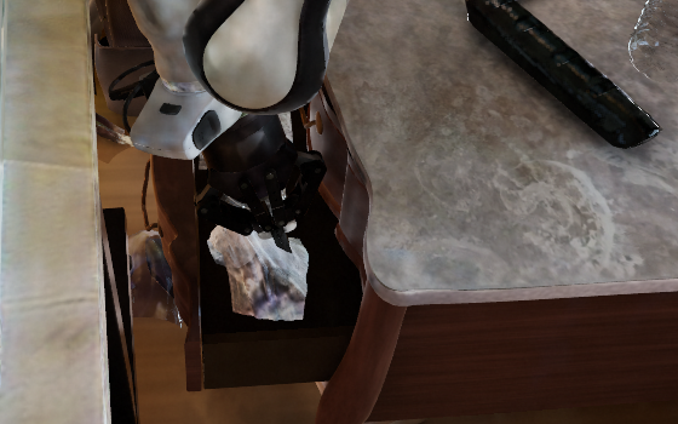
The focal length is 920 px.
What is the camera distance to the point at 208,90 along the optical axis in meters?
0.624

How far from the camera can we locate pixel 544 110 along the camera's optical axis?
83.2cm

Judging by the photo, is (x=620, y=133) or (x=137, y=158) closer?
(x=620, y=133)

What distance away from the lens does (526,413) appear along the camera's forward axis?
1251mm

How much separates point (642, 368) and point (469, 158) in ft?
1.028

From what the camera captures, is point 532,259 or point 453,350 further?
point 453,350

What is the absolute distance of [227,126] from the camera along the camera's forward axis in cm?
74.2

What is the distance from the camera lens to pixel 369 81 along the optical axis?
83.5 centimetres

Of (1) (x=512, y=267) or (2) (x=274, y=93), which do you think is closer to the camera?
(2) (x=274, y=93)

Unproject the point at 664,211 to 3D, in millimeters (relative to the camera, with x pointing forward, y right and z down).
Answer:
(773, 269, -1)

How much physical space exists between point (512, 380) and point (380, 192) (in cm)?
27.9

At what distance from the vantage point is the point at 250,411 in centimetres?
121.7

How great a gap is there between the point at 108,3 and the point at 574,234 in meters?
0.790

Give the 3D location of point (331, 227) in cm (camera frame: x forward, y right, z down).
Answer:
(103.0, -0.9, 1.7)

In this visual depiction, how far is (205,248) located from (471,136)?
0.340 metres

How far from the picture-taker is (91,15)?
140.6 centimetres

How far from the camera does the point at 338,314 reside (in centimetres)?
96.3
